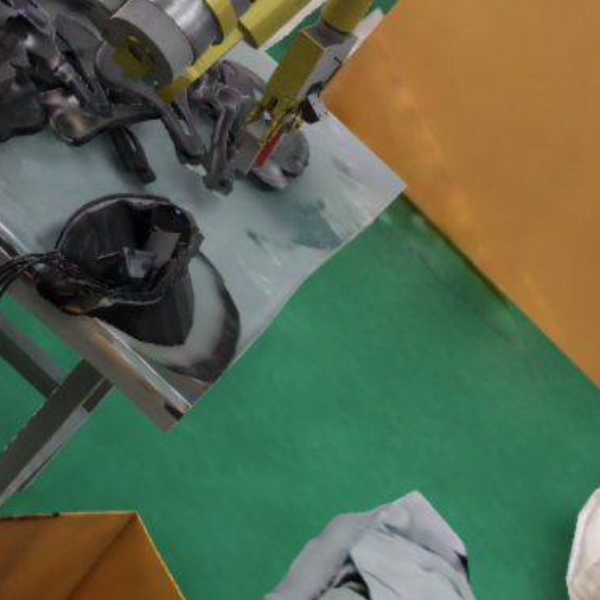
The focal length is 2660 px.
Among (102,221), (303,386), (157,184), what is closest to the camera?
(102,221)

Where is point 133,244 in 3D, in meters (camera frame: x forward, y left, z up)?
(3.417, 0.214, 0.071)

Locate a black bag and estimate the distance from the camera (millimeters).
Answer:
(90,272), 3349 millimeters

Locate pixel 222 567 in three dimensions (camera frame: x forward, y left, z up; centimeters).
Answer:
(443.9, 12.9, -44.7)

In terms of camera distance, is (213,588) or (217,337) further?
(213,588)

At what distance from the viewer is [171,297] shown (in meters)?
3.370

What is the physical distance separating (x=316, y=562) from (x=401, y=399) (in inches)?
50.46

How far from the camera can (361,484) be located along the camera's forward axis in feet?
15.858

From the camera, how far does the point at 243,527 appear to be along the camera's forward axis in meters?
4.543

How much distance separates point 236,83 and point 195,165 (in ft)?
1.135

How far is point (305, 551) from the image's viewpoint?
3.850 meters

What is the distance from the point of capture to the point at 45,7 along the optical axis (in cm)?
374.9

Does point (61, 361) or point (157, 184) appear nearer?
point (157, 184)

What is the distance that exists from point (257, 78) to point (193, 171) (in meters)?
0.414

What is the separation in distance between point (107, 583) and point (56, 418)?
235 millimetres

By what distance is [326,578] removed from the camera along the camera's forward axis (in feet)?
12.547

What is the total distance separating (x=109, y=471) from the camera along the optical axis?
442.7 centimetres

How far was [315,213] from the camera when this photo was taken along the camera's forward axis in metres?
3.818
